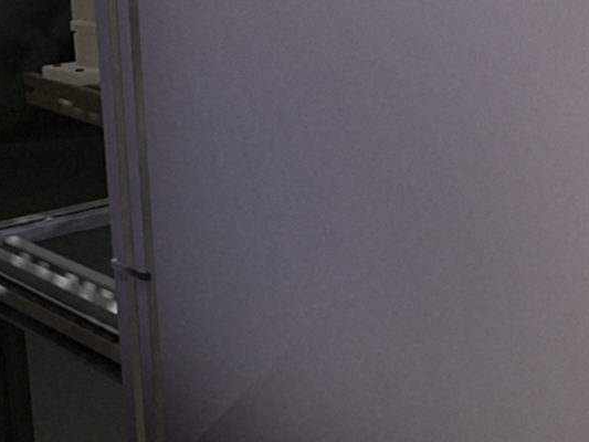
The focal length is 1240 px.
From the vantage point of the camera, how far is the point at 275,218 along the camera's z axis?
0.518m

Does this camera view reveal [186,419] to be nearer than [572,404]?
No

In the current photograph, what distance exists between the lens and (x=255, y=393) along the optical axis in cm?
55.7

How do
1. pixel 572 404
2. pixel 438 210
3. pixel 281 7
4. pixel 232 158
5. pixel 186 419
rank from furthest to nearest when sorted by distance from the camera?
pixel 186 419 > pixel 232 158 > pixel 281 7 > pixel 438 210 > pixel 572 404

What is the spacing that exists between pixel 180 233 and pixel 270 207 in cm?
7.4

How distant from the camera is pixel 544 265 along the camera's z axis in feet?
1.334

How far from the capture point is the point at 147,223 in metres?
0.601

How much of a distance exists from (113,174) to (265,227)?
0.123 meters

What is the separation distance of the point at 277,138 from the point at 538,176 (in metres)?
0.137

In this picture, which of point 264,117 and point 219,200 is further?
point 219,200

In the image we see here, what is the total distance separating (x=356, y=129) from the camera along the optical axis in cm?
46.7

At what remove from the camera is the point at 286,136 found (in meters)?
0.501

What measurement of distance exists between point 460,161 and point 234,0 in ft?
0.445

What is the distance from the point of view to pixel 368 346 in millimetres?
487

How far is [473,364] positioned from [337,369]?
0.260ft

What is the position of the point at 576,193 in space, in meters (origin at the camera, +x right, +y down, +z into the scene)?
(0.089, -0.009, 0.390)

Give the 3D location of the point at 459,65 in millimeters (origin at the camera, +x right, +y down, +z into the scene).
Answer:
(56, -52, 419)

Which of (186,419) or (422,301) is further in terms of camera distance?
(186,419)

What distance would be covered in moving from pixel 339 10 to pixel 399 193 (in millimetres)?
72

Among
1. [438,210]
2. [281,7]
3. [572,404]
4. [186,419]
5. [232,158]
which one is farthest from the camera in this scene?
[186,419]

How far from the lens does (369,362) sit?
1.603ft

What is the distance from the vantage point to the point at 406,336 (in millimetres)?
468

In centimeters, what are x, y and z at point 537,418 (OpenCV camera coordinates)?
(8.3, 6.7, 42.3)
